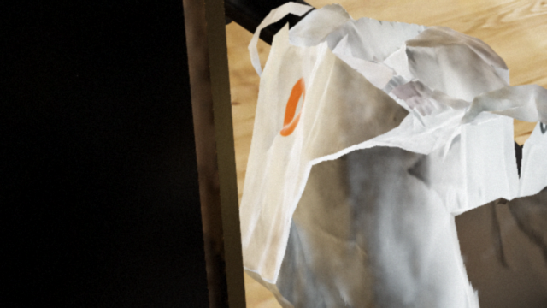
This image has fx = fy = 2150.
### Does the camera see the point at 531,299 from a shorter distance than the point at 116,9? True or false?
false

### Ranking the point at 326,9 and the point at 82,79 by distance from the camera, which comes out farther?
the point at 326,9

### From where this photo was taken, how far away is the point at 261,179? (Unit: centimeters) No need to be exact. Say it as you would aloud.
two hundred forty-two centimetres

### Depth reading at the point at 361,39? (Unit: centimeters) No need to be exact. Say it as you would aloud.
two hundred forty-five centimetres

